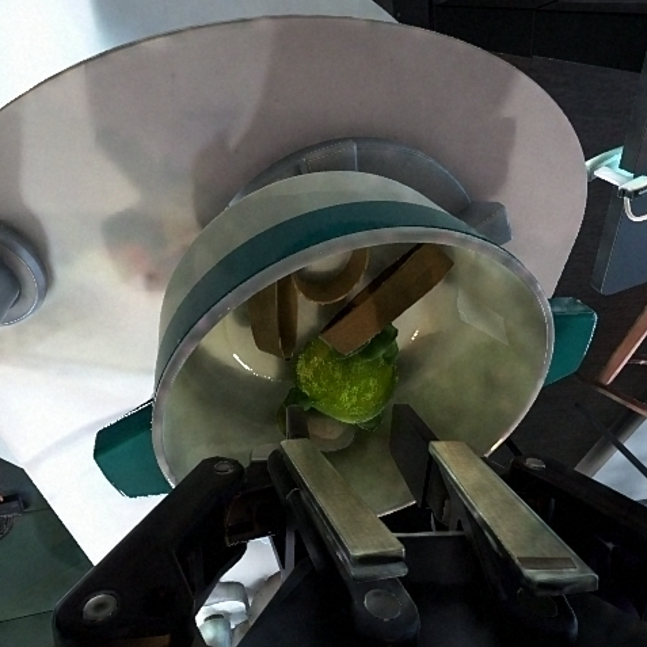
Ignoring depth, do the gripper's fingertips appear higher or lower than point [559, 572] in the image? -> higher
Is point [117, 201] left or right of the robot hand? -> left
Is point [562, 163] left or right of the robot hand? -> right
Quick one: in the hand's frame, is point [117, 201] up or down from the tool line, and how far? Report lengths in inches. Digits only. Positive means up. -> 3.3
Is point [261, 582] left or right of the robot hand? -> left
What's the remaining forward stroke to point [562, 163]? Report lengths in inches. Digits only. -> 1.7
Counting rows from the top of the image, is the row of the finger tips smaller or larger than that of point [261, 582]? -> smaller
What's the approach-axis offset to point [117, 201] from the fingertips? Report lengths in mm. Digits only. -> 16
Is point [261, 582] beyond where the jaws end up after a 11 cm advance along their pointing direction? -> yes
